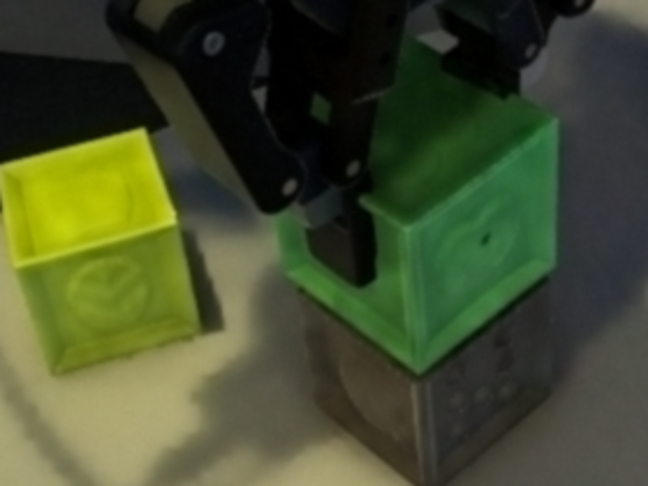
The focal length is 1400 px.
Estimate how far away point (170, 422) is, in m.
0.457
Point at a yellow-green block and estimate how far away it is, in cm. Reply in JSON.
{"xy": [59, 218], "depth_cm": 46.2}
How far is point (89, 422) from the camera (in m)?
0.460
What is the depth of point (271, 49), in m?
0.325
